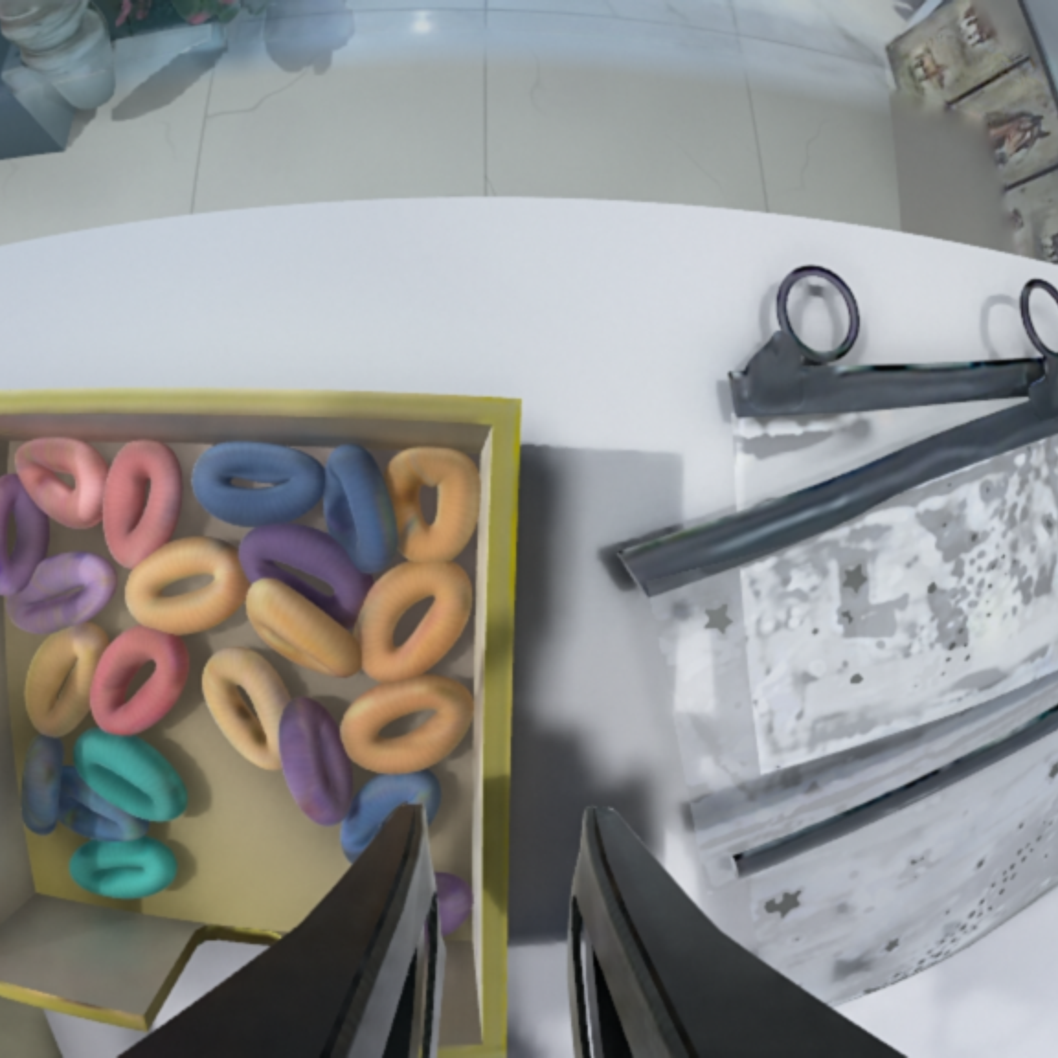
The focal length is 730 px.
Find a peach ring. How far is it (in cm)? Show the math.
Pixel: (449, 616)
Edges: (361, 666), (460, 567)
Apparent size = √((460 − 361)² + (666 − 567)²) = 140 px
True size ≈ 2.7 cm
Distance from the camera = focal length × true size ÷ apparent size = 730 × 2.7 ÷ 140 = 14.1 cm
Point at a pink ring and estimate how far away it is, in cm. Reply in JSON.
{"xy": [136, 529], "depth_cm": 12.8}
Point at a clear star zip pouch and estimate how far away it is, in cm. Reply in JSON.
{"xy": [862, 882], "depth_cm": 13.7}
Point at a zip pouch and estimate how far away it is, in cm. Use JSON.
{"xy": [882, 623], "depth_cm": 14.8}
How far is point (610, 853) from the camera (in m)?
0.078
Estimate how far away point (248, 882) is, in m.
0.137
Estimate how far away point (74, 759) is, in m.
0.125
